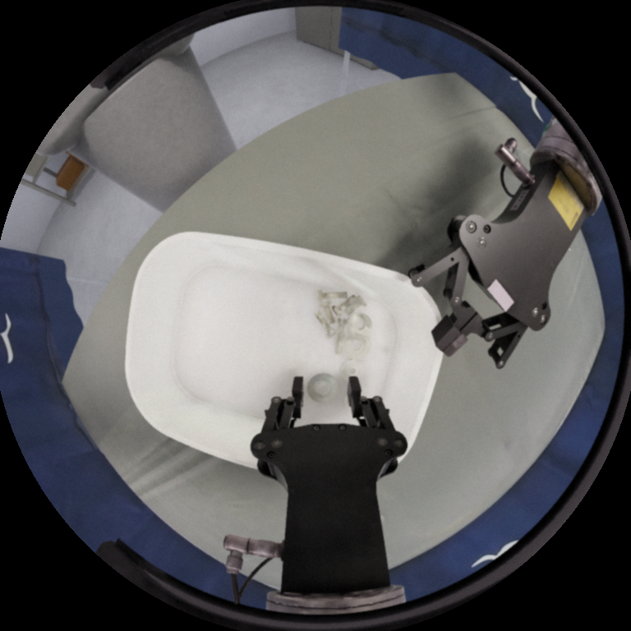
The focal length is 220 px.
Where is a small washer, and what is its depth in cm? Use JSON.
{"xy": [356, 356], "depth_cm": 19.5}
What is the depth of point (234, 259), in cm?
17.3
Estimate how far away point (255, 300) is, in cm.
19.8
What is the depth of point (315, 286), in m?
0.197
